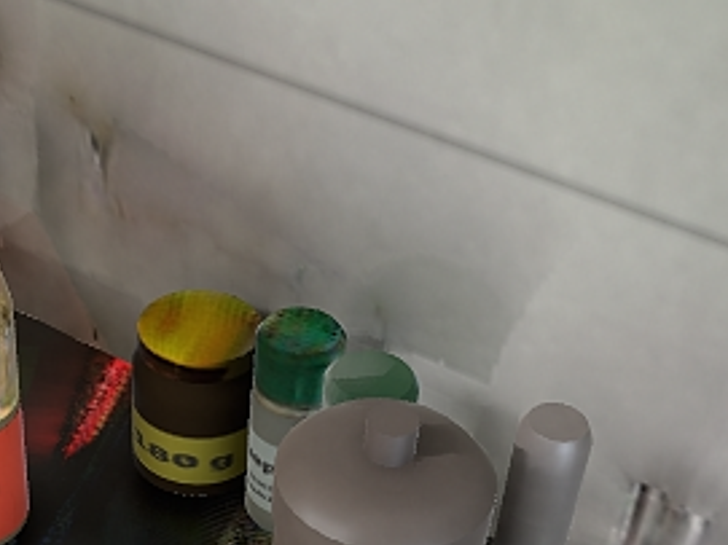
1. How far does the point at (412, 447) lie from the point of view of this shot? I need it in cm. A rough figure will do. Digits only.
50
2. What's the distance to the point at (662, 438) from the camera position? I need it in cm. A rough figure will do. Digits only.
65
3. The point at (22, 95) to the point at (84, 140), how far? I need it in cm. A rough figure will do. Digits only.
4
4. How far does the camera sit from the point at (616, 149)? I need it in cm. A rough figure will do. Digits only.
59
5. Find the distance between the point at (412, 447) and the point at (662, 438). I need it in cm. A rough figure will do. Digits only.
19
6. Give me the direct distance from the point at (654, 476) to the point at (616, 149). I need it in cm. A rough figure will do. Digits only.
16
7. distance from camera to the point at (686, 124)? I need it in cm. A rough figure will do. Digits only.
57
